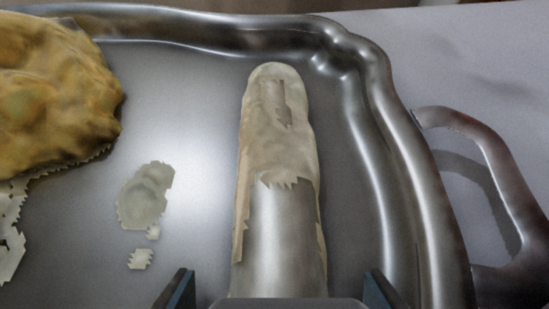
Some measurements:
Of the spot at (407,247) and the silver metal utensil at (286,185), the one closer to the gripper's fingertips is the silver metal utensil at (286,185).
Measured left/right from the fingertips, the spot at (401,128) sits 74 mm right.
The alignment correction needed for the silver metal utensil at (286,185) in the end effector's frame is 4 mm right and 41 mm up.
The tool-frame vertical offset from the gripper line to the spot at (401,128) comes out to 69 mm up.
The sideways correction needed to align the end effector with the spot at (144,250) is 70 mm left.
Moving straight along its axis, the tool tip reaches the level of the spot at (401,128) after 55 mm.
